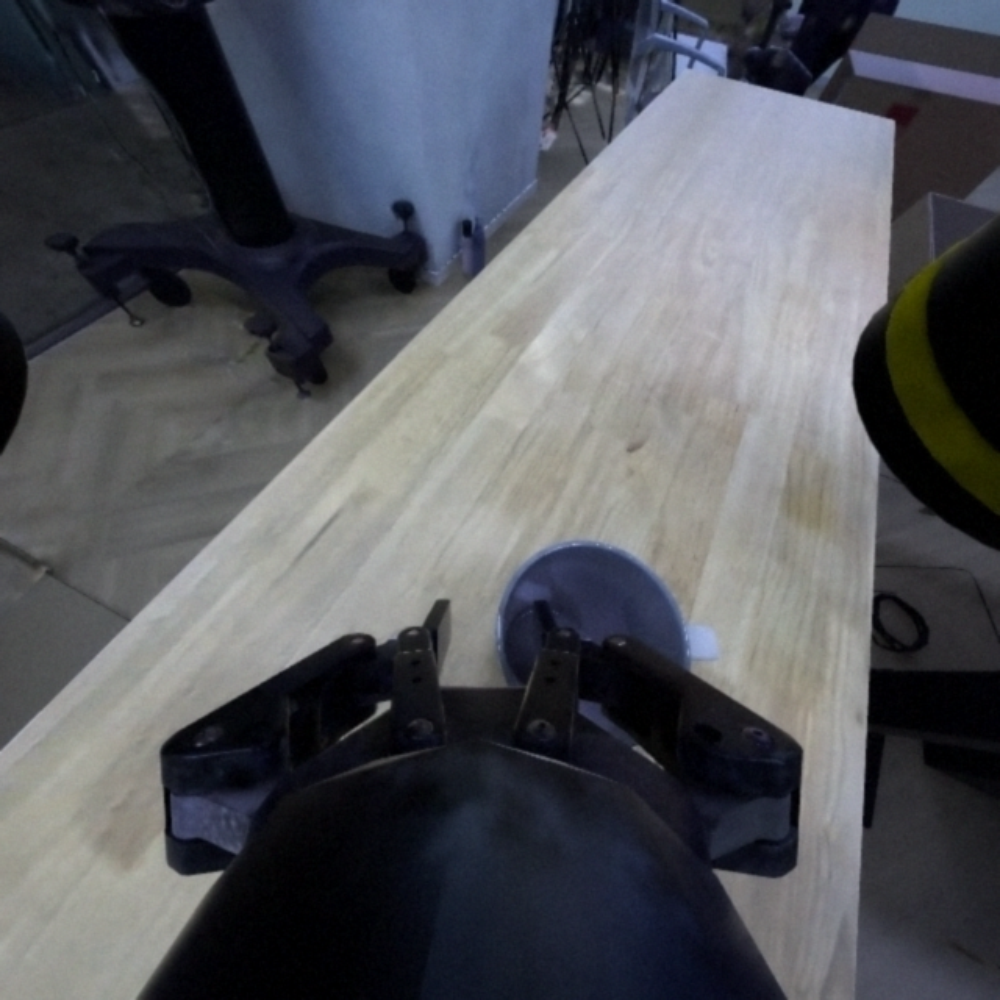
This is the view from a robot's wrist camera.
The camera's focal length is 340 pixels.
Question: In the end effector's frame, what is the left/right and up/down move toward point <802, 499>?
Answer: Move 0.300 metres right and 0.051 metres up.

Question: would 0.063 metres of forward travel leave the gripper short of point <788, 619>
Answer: Yes.

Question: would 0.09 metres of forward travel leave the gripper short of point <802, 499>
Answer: Yes.

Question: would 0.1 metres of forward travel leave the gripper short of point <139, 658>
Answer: No.

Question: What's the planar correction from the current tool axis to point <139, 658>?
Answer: Approximately 0.252 metres left and 0.057 metres down.

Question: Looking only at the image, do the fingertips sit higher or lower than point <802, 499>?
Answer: In the image, the fingertips appear lower than point <802, 499>.

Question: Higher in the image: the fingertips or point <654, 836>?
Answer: The fingertips are higher in the image.

